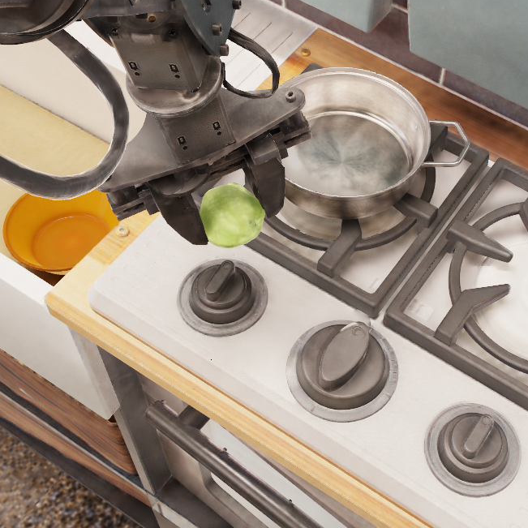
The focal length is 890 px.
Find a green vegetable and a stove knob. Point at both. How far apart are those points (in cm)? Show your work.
Green vegetable: pixel (241, 220), depth ≈ 43.2 cm
Stove knob: pixel (326, 360), depth ≈ 44.8 cm
Gap in the image plane ≈ 8.1 cm
Depth gap = 44.8 - 43.2 = 1.6 cm
Distance = √(gap in the image plane² + depth gap²) = √(8.1² + 1.6²) = 8.3 cm
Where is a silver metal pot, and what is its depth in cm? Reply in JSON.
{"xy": [352, 125], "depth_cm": 54.3}
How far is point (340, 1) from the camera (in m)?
0.559
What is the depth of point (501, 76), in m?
0.529
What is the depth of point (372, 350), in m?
0.465
